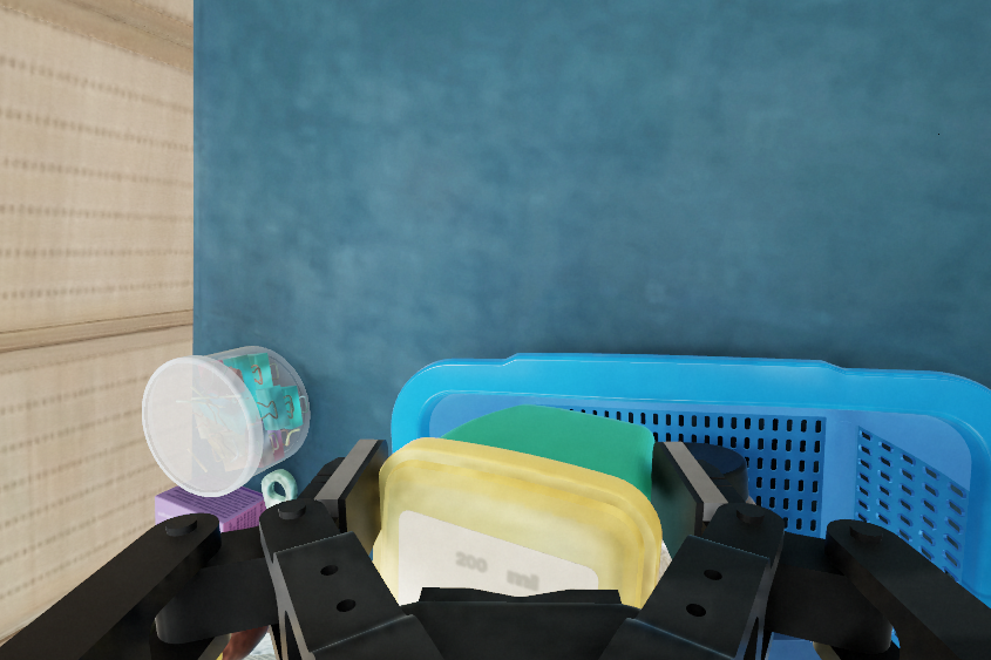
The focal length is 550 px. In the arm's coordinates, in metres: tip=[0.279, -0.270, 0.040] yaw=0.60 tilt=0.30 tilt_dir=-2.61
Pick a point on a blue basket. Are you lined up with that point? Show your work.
Blue basket: pixel (990, 463)
Spot straight below the gripper: (555, 425)
Offset right in the image ~ 0.151 m
Offset up in the image ~ -0.017 m
Image right, in the arm's axes = (cos(yaw), sin(yaw)) = (cos(0.60), sin(0.60)) = (0.825, 0.565)
Image up, in the arm's axes = (-sin(yaw), cos(yaw)) = (-0.565, 0.825)
Move = offset right * image right + offset up * image up = 0.151 * (0.825, 0.565) + (-0.017) * (-0.565, 0.825) = (0.134, 0.071) m
Goal = tip + move = (0.279, -0.270) + (0.134, 0.071) = (0.413, -0.199) m
Distance to move = sqrt(0.134**2 + 0.071**2) = 0.152 m
Lined up (within 0.02 m)? 0.152 >= 0.02, so no
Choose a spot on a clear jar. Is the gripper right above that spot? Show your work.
Clear jar: pixel (289, 420)
Spot straight below the gripper: (555, 425)
Offset right in the image ~ -0.234 m
Offset up in the image ~ -0.066 m
Image right, in the arm's axes = (cos(yaw), sin(yaw)) = (cos(0.60), sin(0.60)) = (0.825, 0.565)
Image up, in the arm's axes = (-sin(yaw), cos(yaw)) = (-0.565, 0.825)
Move = offset right * image right + offset up * image up = -0.234 * (0.825, 0.565) + (-0.066) * (-0.565, 0.825) = (-0.156, -0.187) m
Goal = tip + move = (0.279, -0.270) + (-0.156, -0.187) = (0.123, -0.457) m
Distance to move = sqrt((-0.156)**2 + (-0.187)**2) = 0.244 m
Lined up (within 0.02 m)? 0.244 >= 0.02, so no
